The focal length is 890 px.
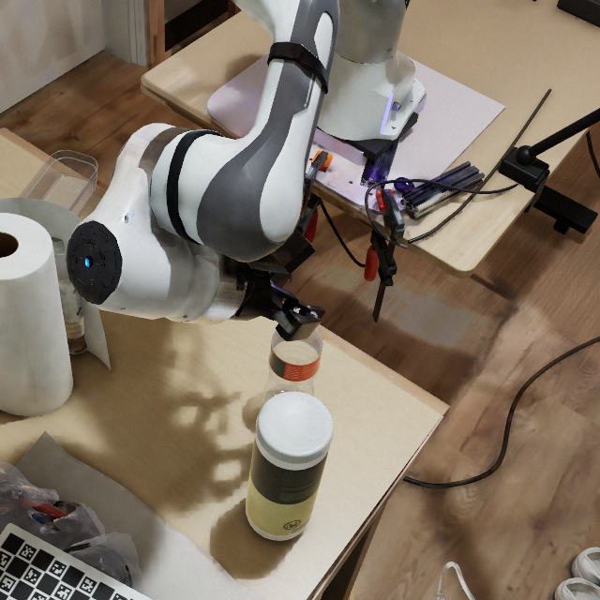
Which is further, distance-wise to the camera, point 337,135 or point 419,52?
point 419,52

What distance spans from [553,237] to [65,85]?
1.564m

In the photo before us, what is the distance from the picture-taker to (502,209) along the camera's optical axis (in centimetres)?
145.4

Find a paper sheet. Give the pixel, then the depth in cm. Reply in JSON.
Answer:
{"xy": [161, 553], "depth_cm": 107.5}

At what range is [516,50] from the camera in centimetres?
174.3

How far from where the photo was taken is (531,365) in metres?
2.275

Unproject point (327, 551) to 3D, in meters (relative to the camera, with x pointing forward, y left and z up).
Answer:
(1.101, -0.034, -0.312)

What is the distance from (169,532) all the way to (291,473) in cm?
22.1

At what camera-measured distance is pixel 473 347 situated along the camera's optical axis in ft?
7.521

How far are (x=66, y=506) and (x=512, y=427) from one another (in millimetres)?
1328

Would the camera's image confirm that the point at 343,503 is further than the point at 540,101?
No

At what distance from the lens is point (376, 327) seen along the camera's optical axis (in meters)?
2.300

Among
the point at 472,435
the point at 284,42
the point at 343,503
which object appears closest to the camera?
the point at 284,42

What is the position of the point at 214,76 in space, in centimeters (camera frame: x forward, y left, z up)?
(159.5, 15.4, 40.2)

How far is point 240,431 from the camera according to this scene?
1195 mm

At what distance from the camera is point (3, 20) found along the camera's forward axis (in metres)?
2.466

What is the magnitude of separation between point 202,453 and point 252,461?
0.173m

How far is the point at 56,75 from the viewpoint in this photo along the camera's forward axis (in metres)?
2.770
